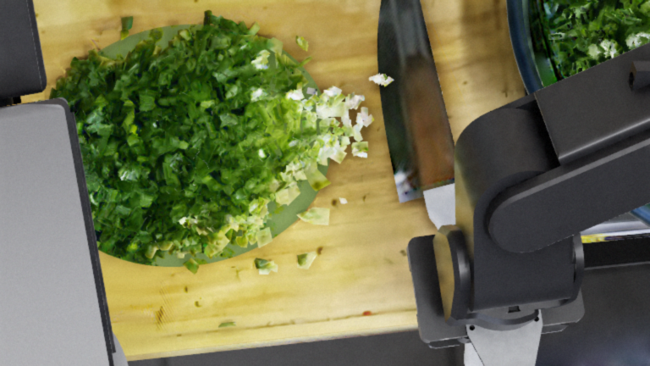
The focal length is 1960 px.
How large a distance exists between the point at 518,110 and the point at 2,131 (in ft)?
1.182

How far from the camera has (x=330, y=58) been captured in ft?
4.636

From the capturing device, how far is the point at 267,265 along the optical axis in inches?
54.24

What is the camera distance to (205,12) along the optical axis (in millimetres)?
1423

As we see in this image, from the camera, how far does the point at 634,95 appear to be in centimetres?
106.0

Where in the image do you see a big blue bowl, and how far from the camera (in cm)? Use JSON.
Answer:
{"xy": [516, 19], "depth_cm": 128.4}

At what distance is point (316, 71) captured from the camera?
1411 millimetres

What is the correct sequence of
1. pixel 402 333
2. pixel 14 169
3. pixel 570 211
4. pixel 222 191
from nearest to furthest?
pixel 14 169
pixel 570 211
pixel 222 191
pixel 402 333

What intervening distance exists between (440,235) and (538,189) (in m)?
0.114

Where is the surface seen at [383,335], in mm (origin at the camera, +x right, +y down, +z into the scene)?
(67, 175, 2251)

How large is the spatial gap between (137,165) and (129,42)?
101 mm

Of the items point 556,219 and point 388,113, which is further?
point 388,113

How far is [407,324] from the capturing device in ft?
4.507

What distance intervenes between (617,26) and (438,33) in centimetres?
16.5

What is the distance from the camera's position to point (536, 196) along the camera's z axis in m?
1.054

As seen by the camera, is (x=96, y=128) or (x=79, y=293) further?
(x=96, y=128)

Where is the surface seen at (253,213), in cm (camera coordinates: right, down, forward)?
(-4.9, 2.1, 135.5)

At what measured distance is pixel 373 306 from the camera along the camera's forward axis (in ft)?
4.517
